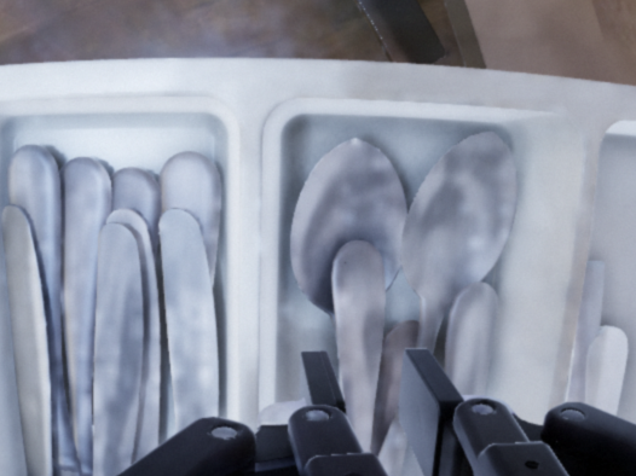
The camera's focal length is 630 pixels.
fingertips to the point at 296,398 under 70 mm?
Yes
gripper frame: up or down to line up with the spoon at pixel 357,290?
Up
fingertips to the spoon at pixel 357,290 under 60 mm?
Yes
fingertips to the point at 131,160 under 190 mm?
Yes
